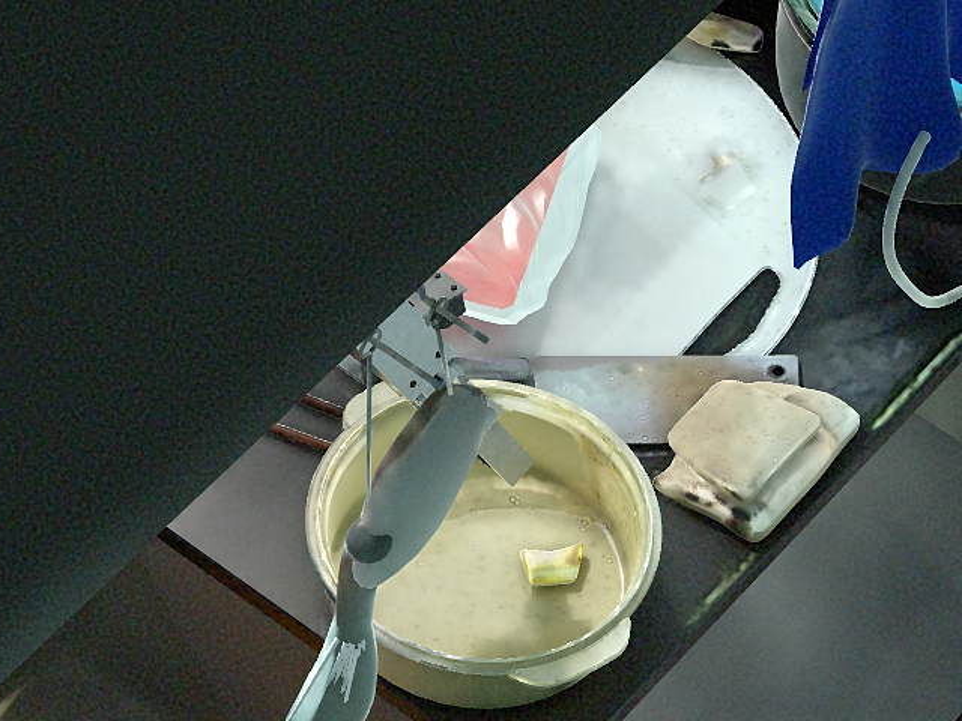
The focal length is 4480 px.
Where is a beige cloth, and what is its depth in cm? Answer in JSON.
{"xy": [758, 454], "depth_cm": 281.3}
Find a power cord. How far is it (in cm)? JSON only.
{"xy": [923, 141], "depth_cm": 263.2}
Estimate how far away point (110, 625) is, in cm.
294.4
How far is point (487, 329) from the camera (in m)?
2.91
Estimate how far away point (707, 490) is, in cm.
281.4
